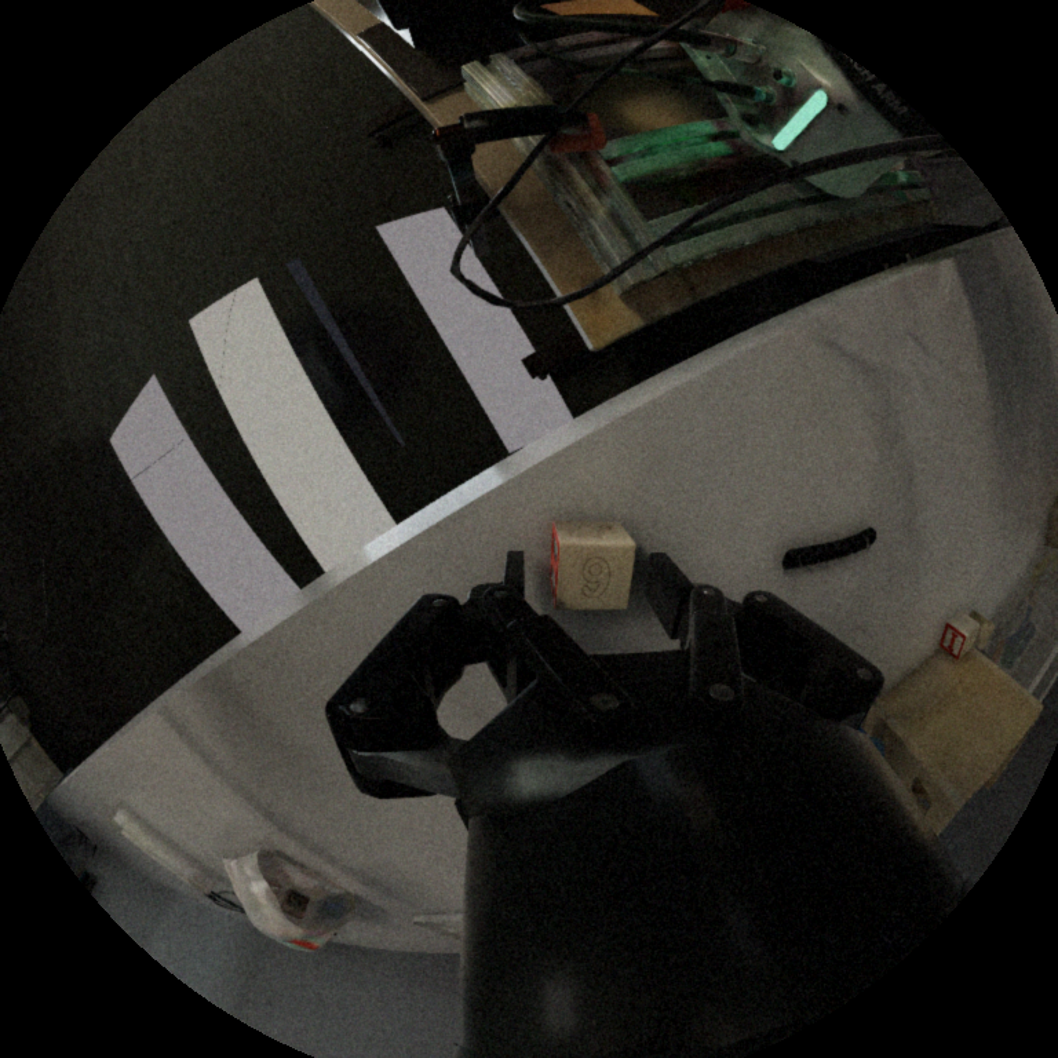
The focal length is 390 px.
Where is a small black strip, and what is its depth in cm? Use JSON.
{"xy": [856, 544], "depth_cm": 17.3}
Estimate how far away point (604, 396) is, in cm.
116.1
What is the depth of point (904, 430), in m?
0.162
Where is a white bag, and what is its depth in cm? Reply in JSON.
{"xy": [299, 896], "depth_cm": 28.8}
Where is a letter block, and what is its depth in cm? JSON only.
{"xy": [583, 553], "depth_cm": 14.8}
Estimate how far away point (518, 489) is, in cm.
17.1
